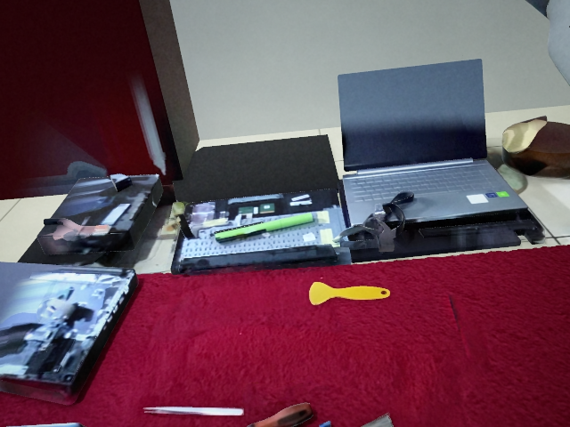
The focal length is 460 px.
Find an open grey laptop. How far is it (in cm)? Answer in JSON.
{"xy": [387, 120], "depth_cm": 101.4}
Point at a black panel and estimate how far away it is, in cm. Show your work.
Pixel: (252, 166)
Endpoints: (184, 177), (334, 163)
Span in the image = √((334 - 184)² + (177 - 163)²) = 151 px
Actual span ≈ 37.8 cm
Distance from the camera = focal length · actual span / span in the image = 460 · 37.8 / 151 = 115.2 cm
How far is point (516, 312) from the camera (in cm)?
68.2
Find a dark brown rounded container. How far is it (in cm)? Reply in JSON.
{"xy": [526, 143], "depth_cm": 97.1}
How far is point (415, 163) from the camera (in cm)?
101.5
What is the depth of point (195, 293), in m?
0.790
